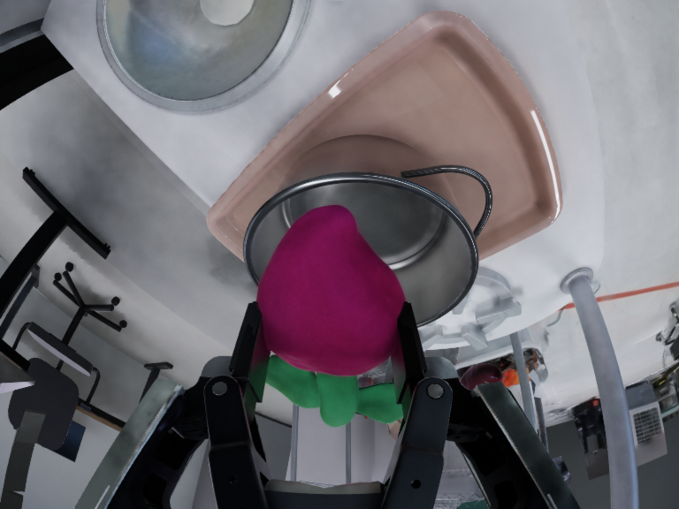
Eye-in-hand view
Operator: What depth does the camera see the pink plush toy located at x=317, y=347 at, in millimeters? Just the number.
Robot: 100
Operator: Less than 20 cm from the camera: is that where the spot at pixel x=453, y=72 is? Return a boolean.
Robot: true
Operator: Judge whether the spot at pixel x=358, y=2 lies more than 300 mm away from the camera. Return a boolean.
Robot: false
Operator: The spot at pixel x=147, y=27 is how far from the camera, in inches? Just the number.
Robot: 6.0
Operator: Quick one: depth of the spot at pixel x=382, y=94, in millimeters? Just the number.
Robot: 135
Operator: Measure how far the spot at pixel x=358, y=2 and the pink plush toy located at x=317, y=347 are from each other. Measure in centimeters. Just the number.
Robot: 17.1
